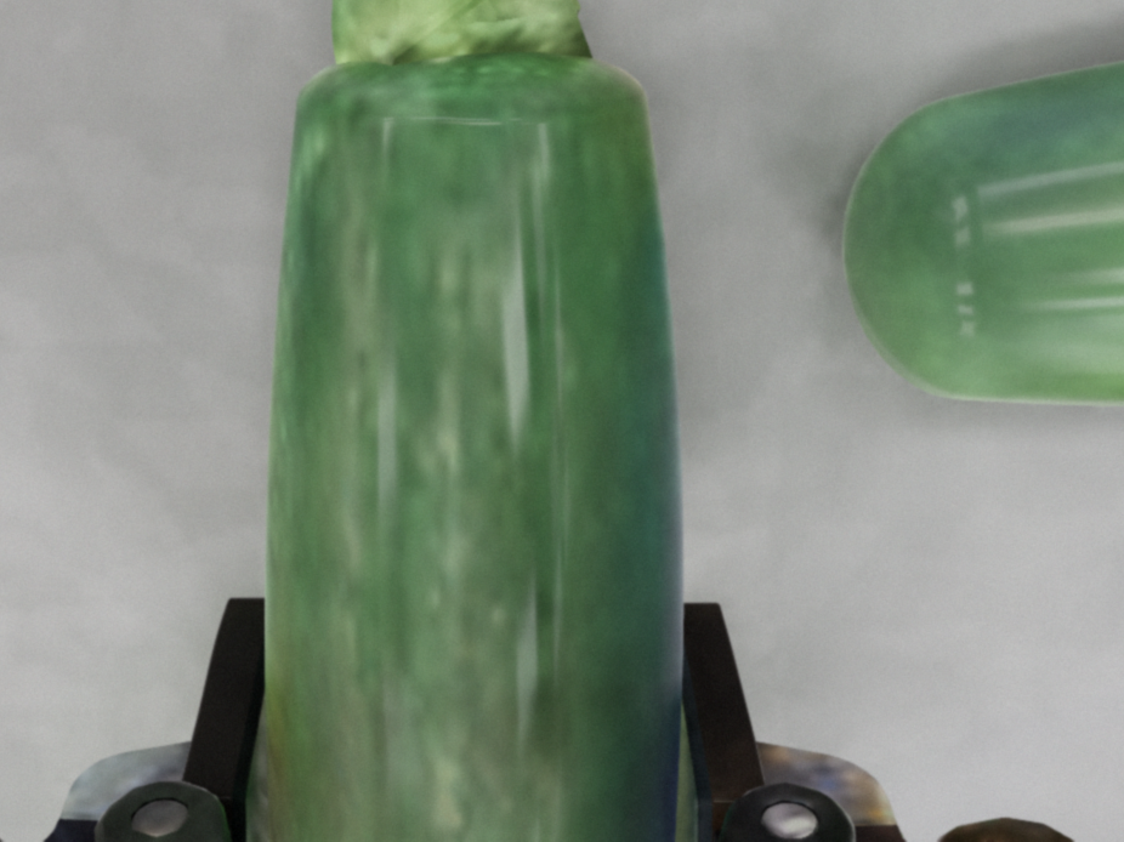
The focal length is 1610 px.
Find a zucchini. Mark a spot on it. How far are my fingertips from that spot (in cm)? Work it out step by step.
Where the fingertips would meet: pixel (474, 661), depth: about 19.5 cm
Zucchini: pixel (483, 365), depth: about 14.0 cm
Forward = object depth - fingertip depth = 14.0 - 19.5 = -5.5 cm
Right of the fingertips: about 0.1 cm
Down from the fingertips: about -3.9 cm
Total distance = sqrt(forward^2 + right^2 + down^2) = sqrt((-5.5)^2 + 0.1^2 + (-3.9)^2) = 6.7 cm
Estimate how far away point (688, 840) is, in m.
0.167
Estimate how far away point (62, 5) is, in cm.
18.6
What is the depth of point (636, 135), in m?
0.147
